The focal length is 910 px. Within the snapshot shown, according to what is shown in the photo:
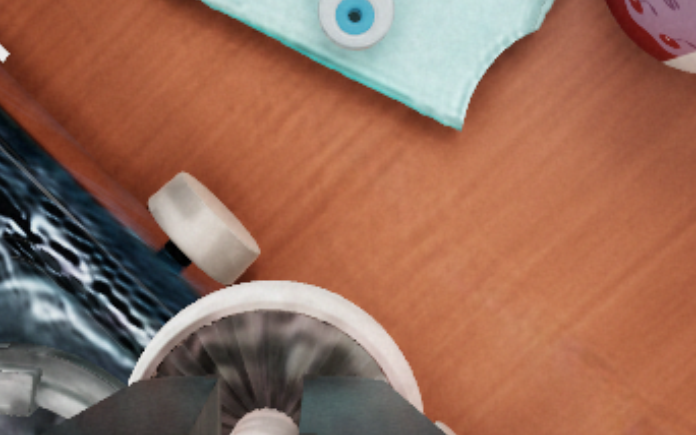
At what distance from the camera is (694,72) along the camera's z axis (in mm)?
243

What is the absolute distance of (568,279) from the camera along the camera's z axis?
9.76 inches

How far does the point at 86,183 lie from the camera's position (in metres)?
0.21

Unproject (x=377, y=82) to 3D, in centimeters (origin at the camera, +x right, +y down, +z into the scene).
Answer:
(0.8, -3.5, 23.4)

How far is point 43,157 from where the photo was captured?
0.20 m

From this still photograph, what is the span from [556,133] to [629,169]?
2.2cm

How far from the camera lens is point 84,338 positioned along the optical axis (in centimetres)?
20.5

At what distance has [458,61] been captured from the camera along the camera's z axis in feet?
0.77

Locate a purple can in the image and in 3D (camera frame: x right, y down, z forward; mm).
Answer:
[646,5], at (71, -51, 220)

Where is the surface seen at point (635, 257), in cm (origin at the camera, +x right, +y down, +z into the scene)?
(7.7, 1.1, 24.8)

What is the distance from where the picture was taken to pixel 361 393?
11.8 cm

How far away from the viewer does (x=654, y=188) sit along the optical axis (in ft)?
0.81
